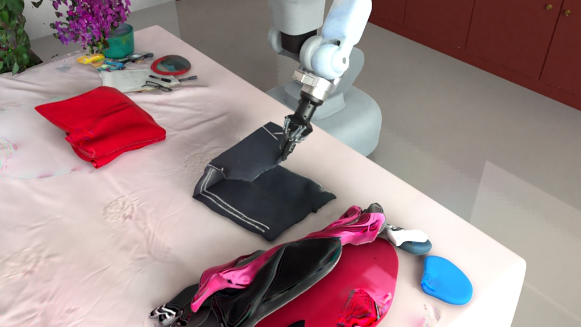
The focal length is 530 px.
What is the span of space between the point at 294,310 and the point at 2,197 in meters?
1.03

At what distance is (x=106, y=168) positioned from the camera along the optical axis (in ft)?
5.70

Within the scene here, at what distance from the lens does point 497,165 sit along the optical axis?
251.9cm

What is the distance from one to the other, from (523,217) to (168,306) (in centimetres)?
159.9

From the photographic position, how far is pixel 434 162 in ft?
8.36

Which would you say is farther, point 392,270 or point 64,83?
point 64,83

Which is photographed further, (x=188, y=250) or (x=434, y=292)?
(x=188, y=250)

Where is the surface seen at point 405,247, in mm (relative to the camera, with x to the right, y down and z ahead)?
(299, 217, 1374)

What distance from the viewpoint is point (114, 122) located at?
1795 millimetres

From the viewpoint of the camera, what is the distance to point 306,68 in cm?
217.5

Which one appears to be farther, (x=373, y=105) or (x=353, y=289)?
(x=373, y=105)

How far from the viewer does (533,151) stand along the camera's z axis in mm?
2603

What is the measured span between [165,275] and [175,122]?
70.9cm

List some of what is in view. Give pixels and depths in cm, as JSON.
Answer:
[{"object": "folded dark garment", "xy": [272, 192], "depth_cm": 160.8}, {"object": "folded red garment", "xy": [109, 131], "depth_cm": 175.5}]

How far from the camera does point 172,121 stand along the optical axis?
6.368 ft

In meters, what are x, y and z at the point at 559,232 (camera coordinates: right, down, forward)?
(1.101, 0.282, 2.165)

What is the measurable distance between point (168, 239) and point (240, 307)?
45.0 cm

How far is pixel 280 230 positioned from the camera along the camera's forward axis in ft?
4.83
